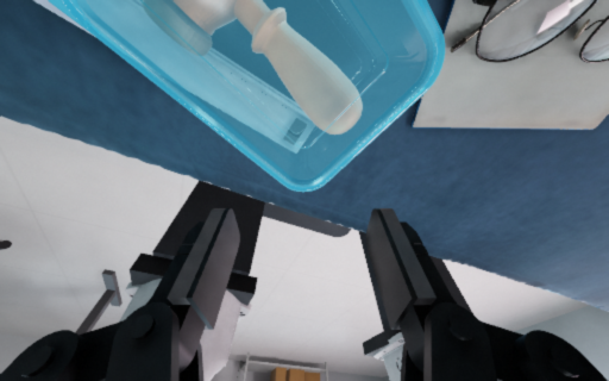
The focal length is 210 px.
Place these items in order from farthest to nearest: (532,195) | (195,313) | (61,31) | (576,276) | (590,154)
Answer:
1. (576,276)
2. (532,195)
3. (590,154)
4. (61,31)
5. (195,313)

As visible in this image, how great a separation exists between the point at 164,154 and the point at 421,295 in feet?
0.745

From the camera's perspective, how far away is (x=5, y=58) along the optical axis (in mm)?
153

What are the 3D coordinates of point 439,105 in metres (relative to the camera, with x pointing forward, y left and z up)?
(0.170, -0.108, 0.068)

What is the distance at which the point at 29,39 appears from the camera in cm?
14.6

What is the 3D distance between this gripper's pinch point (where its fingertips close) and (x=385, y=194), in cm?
16.8

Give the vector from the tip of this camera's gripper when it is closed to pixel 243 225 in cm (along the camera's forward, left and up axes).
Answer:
(30.6, 11.3, -5.0)

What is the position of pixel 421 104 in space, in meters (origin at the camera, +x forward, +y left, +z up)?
(0.169, -0.093, 0.068)

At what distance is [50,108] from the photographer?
0.175 m

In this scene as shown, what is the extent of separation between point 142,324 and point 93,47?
19.8cm

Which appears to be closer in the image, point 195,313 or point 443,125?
point 195,313

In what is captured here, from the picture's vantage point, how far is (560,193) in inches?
9.10

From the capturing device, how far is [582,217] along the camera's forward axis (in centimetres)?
25.4

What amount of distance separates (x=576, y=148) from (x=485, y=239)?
13.4 centimetres

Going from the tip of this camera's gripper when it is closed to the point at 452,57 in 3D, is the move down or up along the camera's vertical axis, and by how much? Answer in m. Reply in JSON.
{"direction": "up", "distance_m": 0.109}

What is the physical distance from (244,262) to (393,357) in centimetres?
41.9

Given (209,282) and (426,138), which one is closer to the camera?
(209,282)

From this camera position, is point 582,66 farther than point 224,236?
Yes

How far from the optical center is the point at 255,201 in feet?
1.488

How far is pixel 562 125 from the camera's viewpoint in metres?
0.180

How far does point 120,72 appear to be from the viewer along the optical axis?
0.159 meters

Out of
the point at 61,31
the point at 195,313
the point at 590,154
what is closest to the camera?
the point at 195,313

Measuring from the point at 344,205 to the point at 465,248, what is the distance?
0.193 metres

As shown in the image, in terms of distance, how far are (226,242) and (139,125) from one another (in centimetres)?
17.1

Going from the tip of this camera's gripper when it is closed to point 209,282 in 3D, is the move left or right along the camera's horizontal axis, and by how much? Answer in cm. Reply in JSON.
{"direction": "left", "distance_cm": 2.9}

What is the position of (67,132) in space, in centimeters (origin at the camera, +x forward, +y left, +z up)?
(18.8, 21.0, 5.1)

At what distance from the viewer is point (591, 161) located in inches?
8.10
